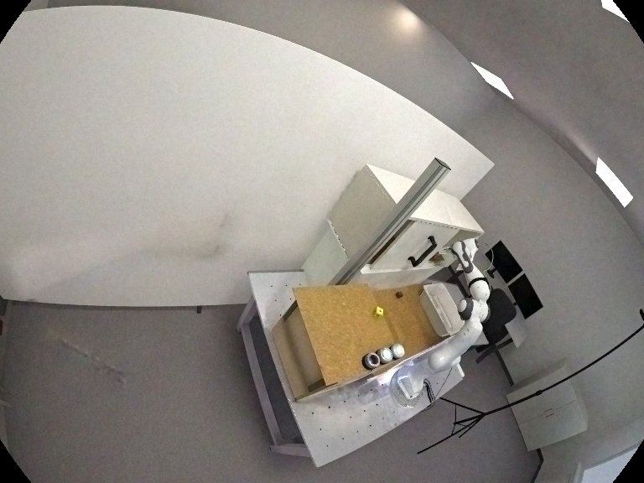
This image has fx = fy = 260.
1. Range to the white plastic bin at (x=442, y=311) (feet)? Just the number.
5.9
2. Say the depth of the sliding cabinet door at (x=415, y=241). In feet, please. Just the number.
4.2
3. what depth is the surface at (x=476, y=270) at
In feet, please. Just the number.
4.2
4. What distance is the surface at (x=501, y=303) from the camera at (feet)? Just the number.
8.0
